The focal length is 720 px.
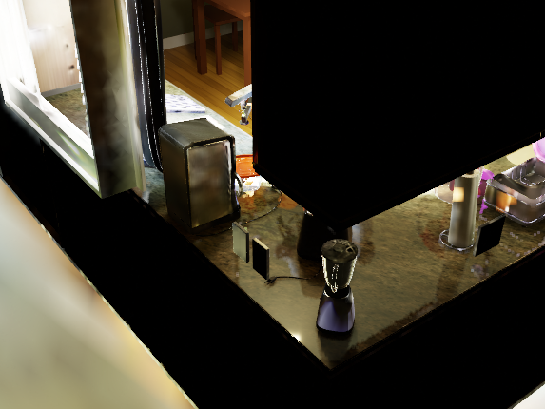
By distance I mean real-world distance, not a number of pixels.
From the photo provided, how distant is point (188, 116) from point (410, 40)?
1930 mm

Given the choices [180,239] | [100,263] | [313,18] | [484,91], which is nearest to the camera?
[313,18]

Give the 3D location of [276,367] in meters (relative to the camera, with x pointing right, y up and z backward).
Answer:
(0.013, -0.540, -2.385)

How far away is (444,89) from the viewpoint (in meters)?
1.82

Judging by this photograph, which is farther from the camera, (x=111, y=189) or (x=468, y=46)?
(x=111, y=189)

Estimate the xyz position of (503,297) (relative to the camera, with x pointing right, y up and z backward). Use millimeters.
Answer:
(837, -336, -2598)

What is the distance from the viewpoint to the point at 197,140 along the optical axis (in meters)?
2.49

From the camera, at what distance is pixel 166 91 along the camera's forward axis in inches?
144.84

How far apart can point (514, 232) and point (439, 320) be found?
0.53 metres

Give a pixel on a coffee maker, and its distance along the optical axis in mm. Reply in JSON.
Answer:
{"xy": [209, 176], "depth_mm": 2572}

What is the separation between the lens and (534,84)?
2.07 meters

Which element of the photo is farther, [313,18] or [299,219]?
[299,219]

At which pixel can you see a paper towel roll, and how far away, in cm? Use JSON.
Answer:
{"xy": [462, 209], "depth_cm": 250.7}

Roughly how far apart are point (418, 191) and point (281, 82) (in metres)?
0.48

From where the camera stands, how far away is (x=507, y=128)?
2.09 metres

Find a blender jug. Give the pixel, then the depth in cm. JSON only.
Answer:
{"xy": [343, 259], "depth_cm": 207.0}

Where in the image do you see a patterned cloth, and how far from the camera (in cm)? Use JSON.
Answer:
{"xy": [181, 103], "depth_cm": 351.8}

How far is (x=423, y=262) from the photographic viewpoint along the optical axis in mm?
2522

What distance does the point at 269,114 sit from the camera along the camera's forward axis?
1.91 m

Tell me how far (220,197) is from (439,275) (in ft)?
2.72

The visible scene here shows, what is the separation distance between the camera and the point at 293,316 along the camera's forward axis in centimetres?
228.9
